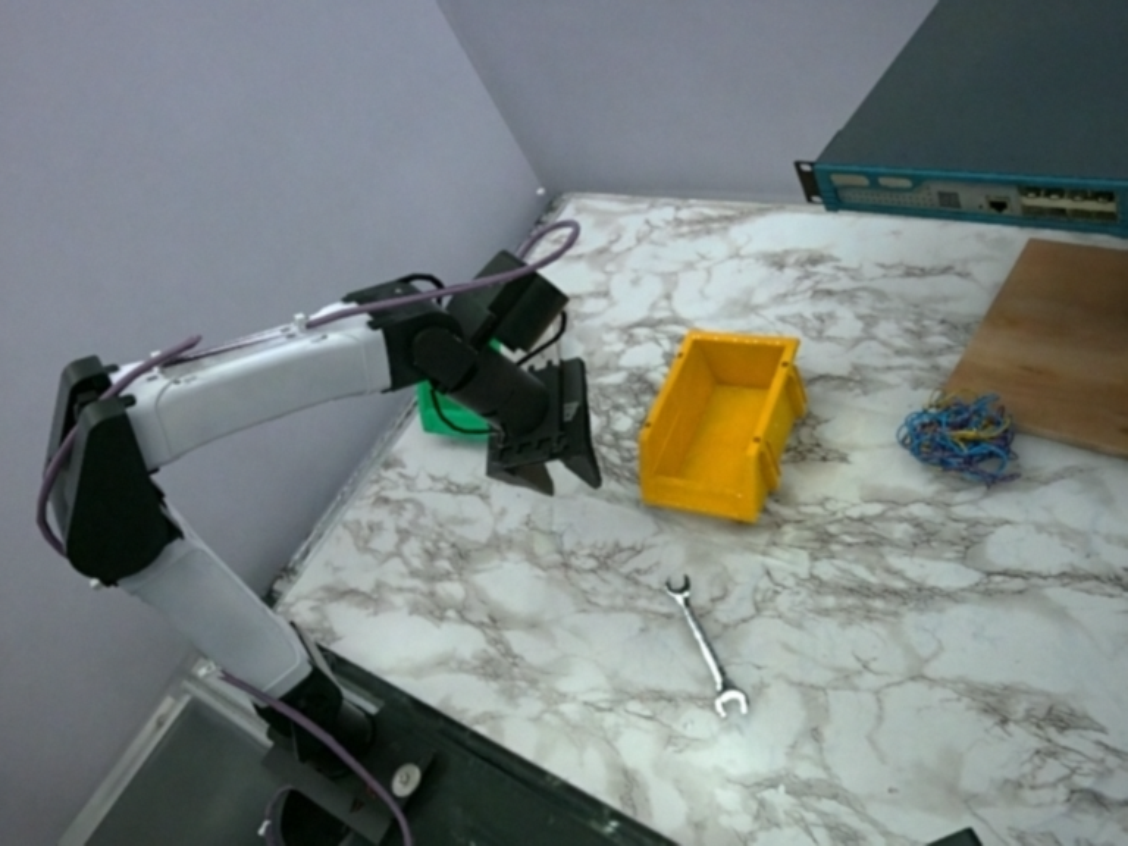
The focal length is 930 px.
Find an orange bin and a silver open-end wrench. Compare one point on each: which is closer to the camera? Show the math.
Orange bin: at (736, 411), depth ≈ 97.5 cm
Silver open-end wrench: at (693, 620), depth ≈ 84.4 cm
Compare the depths: 84.4 < 97.5
Closer to the camera: silver open-end wrench
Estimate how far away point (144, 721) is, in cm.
104.9
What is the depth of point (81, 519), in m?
0.597
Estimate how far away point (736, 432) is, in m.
0.958
